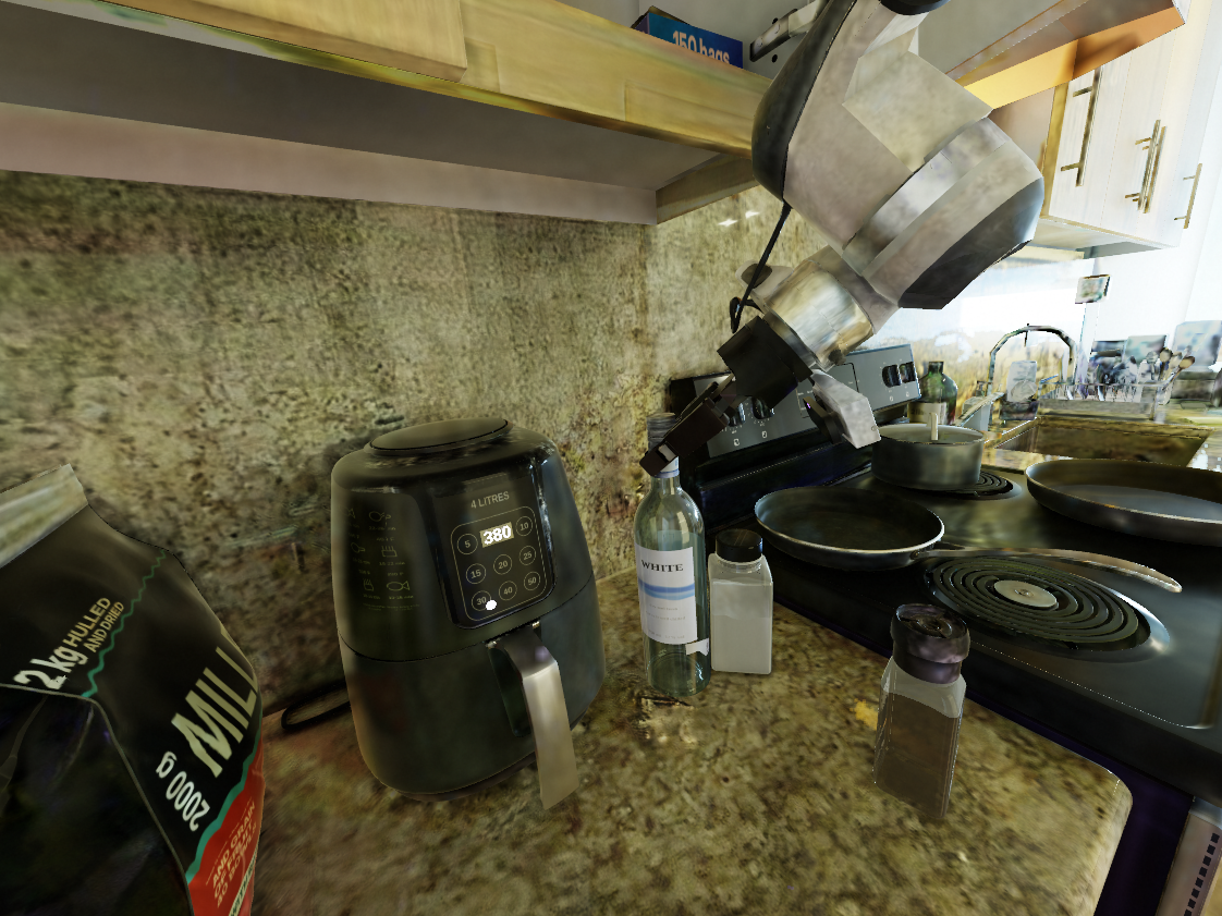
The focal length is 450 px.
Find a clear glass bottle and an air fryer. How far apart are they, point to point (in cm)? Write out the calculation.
Clear glass bottle: at (681, 647), depth ≈ 47.4 cm
Air fryer: at (464, 689), depth ≈ 38.2 cm
Gap in the image plane ≈ 20.0 cm
Depth gap = 47.4 - 38.2 = 9.2 cm
Distance = sqrt(gap in the image plane^2 + depth gap^2) = sqrt(20.0^2 + 9.2^2) = 22.0 cm
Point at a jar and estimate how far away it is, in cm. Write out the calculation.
Position in the image: (737, 590)
Opposite edges: (709, 613), (773, 613)
Span in the image = 773 - 709 = 64 px
Physical span ≈ 7.3 cm
Depth = focal length * physical span / span in the image = 450 * 7.3 / 64 = 51.3 cm
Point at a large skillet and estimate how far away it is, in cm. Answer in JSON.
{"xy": [1181, 498], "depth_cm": 78.9}
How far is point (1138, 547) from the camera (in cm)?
67.3
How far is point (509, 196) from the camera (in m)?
0.599
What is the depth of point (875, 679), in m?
0.531
